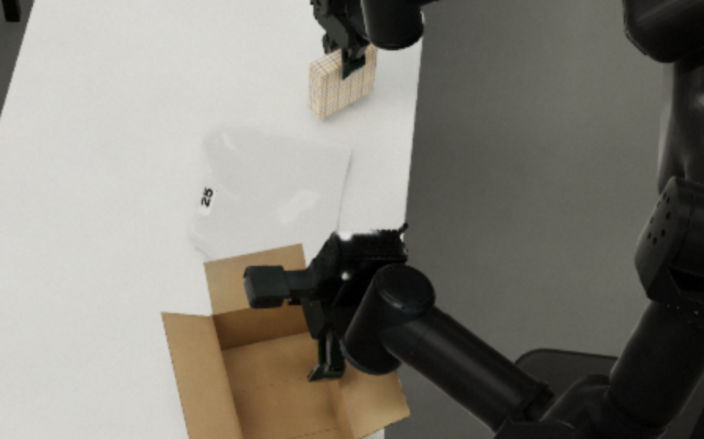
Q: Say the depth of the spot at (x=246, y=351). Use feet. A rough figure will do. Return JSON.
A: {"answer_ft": 7}
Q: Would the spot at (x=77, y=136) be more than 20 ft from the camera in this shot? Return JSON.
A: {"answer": false}
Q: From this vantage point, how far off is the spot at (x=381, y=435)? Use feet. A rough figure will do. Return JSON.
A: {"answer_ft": 7}
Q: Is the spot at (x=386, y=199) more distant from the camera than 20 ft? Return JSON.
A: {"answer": false}
